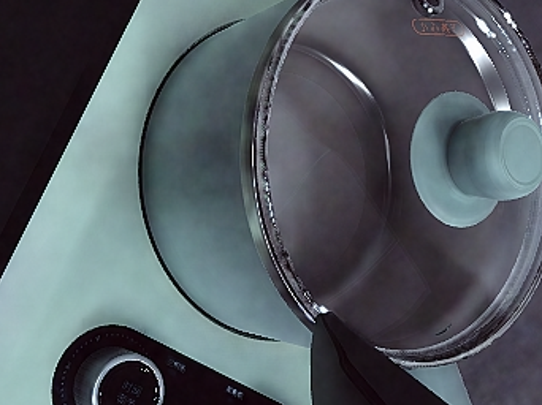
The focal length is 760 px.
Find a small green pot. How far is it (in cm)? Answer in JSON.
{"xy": [219, 212], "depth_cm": 27.9}
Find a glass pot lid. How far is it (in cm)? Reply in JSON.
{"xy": [363, 203], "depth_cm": 26.0}
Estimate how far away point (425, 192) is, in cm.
26.7
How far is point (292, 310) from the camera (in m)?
0.270
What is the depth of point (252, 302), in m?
0.293
